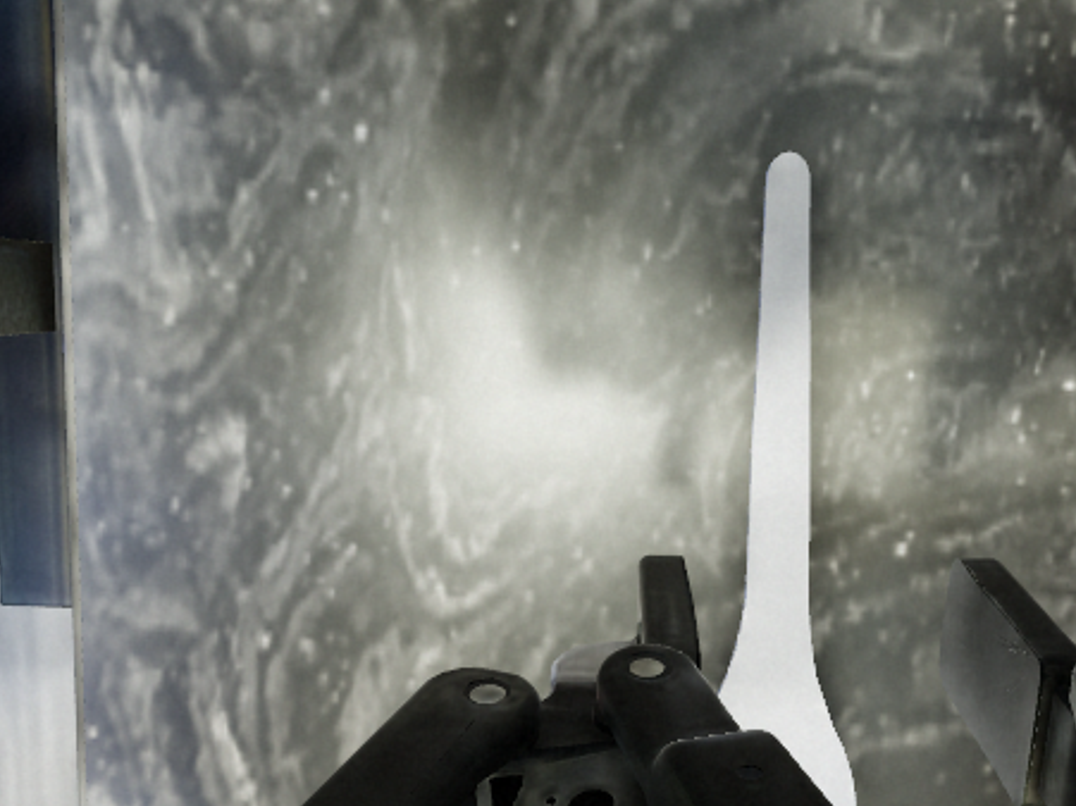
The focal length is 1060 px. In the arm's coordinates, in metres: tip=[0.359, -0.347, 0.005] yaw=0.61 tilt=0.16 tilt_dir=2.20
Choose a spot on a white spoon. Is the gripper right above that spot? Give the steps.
White spoon: pixel (755, 673)
Where the gripper would land: (780, 561)
Error right in the image ≈ -0.003 m
Error up in the image ≈ -0.022 m
Image right, in the arm's axes = (cos(yaw), sin(yaw)) = (cos(0.61), sin(0.61)) = (0.820, 0.573)
Image up, in the arm's axes = (-sin(yaw), cos(yaw)) = (-0.573, 0.820)
Move = error right · image right + error up · image up = -0.003 · (0.820, 0.573) + (-0.022) · (-0.573, 0.820) = (0.010, -0.020) m
New position = tip + move = (0.359, -0.347) + (0.010, -0.020) = (0.369, -0.367) m
Length of the move = √(0.010² + (-0.020)²) = 0.022 m
Lined up (within 0.02 m)? 0.022 ≥ 0.02, so no
